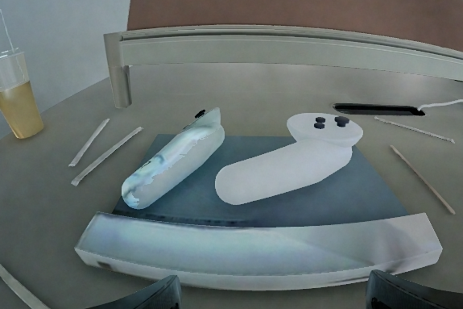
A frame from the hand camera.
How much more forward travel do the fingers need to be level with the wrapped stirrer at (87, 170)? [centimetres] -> I'd say 14.6 centimeters.
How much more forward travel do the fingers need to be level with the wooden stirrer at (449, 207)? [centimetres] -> I'd say 9.7 centimeters.
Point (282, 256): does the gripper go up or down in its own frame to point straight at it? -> It's down.
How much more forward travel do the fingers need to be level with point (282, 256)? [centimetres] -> I'd say 4.6 centimeters.
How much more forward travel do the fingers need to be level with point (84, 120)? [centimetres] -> I'd say 28.0 centimeters.
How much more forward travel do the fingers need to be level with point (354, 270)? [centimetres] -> I'd say 3.5 centimeters.
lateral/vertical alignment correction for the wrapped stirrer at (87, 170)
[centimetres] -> Move 19.5 centimeters left and 0.2 centimeters up.
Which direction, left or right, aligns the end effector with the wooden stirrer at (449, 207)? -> From what I can see, right.
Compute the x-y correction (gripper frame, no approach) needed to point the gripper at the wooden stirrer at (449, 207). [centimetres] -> You'd move 17.9 centimeters right and 2.4 centimeters down.
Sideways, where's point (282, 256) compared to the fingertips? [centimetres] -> It comes to 0.7 centimeters right.
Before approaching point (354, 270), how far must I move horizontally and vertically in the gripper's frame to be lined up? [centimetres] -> Shift 4.9 centimeters right and 2.1 centimeters down.
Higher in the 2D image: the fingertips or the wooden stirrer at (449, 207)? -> The wooden stirrer at (449, 207) is higher in the 2D image.
